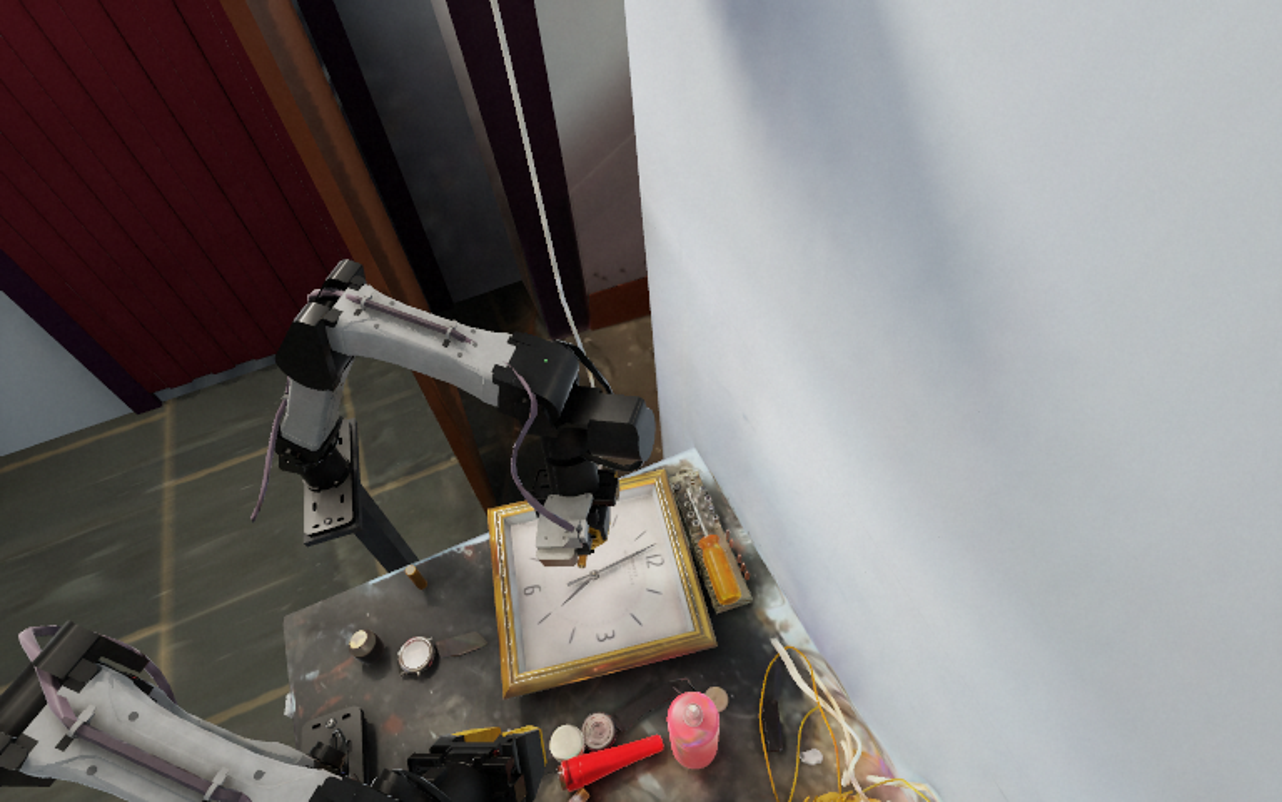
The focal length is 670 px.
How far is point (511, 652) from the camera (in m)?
0.82
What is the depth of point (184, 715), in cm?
53.4
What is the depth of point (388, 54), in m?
1.79
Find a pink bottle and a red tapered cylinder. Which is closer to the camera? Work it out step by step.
Pink bottle: pixel (705, 746), depth ≈ 67.9 cm
Red tapered cylinder: pixel (626, 754), depth ≈ 76.2 cm
Compare the depths: 67.9 < 76.2
Closer: pink bottle
